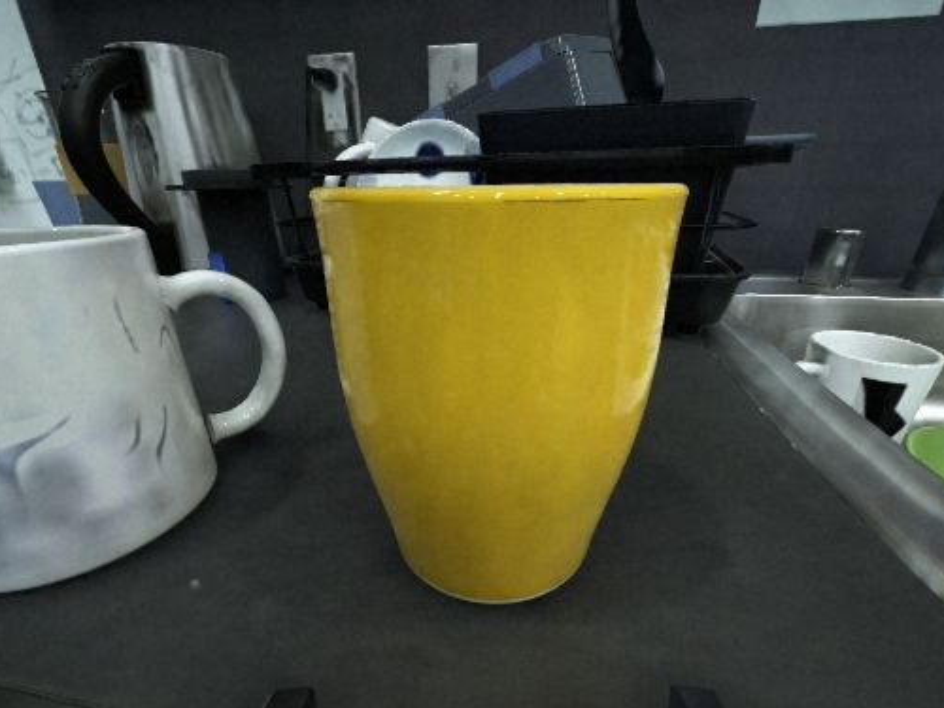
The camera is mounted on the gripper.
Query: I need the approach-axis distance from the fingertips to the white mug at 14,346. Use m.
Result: 0.038 metres.
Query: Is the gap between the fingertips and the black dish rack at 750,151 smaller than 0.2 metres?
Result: No.
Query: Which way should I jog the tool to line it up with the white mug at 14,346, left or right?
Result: Left.
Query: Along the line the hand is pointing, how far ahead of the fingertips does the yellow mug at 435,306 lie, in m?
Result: 0.009 metres.
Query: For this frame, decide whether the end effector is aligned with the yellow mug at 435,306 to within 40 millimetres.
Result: No.
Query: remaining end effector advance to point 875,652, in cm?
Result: 2.5 centimetres.
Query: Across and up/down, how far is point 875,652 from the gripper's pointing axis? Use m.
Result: 0.097 metres right; 0.012 metres down.
